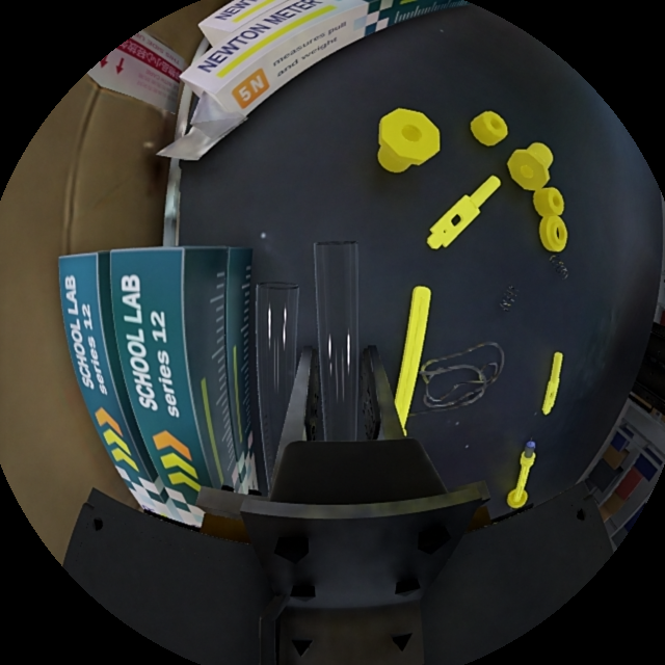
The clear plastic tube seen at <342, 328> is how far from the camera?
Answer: 10 centimetres
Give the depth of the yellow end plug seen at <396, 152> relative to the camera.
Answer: 7 centimetres
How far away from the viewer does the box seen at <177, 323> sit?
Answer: 6 centimetres
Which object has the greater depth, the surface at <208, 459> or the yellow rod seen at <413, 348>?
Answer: The yellow rod seen at <413, 348>
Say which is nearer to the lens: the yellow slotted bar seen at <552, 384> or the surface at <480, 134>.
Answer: The surface at <480, 134>
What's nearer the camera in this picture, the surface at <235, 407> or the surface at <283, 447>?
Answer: The surface at <283, 447>
